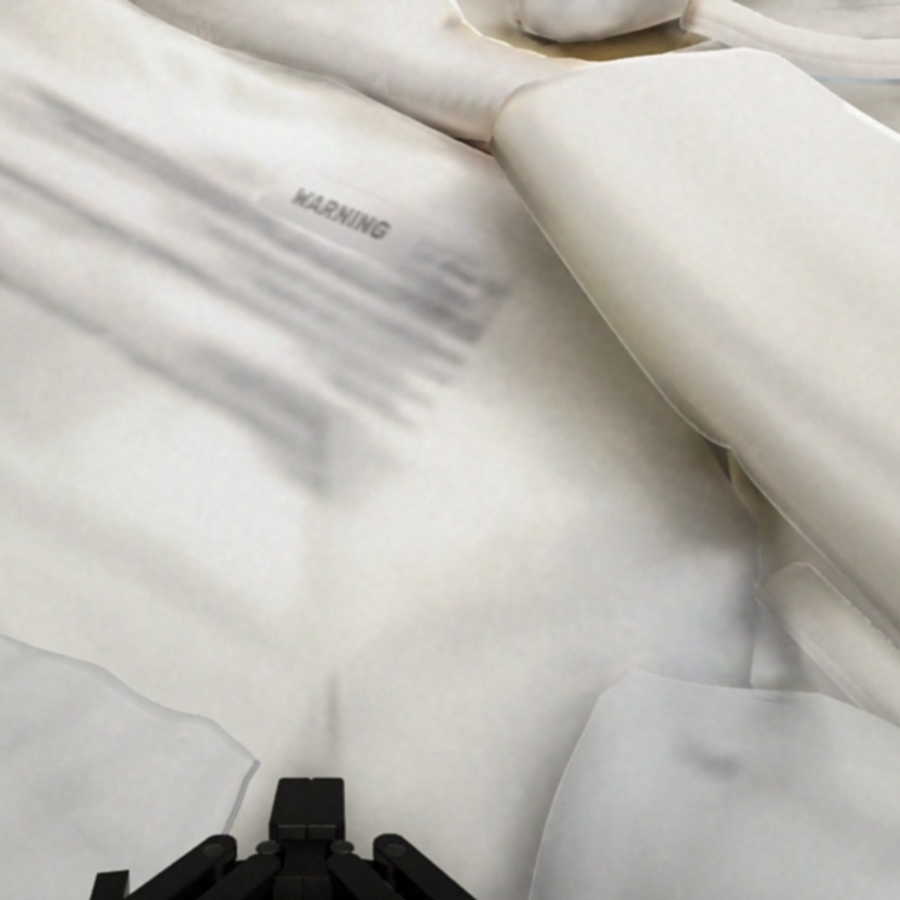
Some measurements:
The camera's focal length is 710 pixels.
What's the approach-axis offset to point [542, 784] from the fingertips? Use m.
0.007
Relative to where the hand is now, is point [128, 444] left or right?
left
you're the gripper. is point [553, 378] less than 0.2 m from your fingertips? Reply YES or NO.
YES
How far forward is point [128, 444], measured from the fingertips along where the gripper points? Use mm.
53
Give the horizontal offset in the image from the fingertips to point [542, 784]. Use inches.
2.2 right
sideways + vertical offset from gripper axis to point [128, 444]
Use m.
0.058 left, 0.082 up
